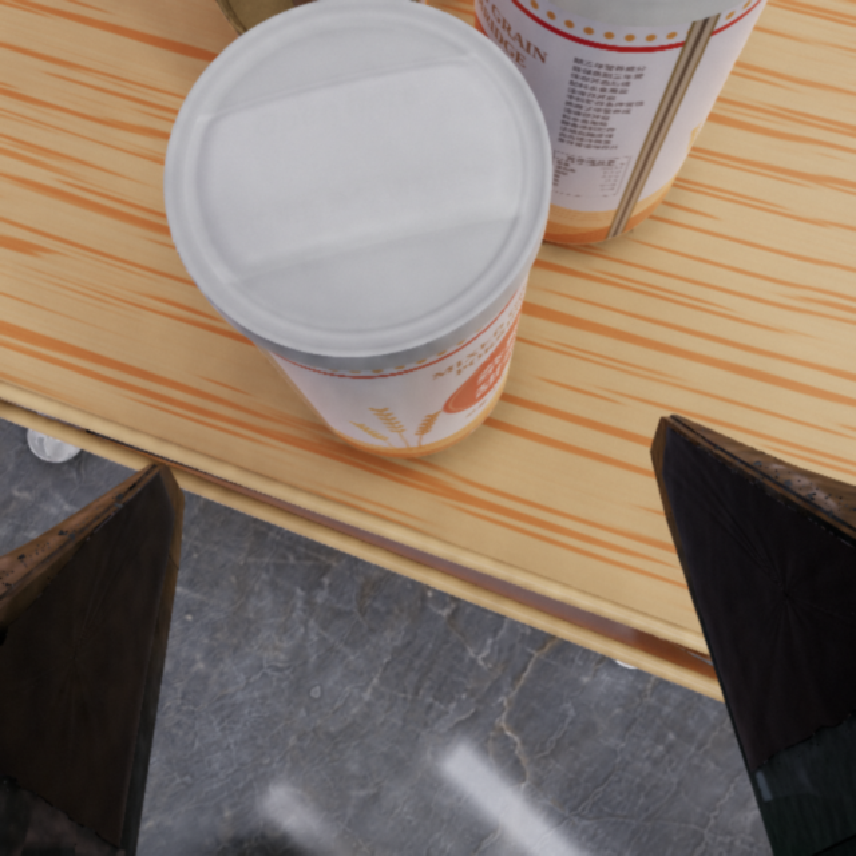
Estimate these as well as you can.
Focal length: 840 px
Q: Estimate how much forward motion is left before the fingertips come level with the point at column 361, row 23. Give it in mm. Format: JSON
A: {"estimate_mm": 61}
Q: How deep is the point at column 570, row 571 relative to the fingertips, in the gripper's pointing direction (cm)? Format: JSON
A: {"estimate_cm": 2.3}
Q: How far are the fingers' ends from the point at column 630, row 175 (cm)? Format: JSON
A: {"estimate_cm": 11.4}
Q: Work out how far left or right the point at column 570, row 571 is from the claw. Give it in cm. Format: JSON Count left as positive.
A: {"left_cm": -4.7}
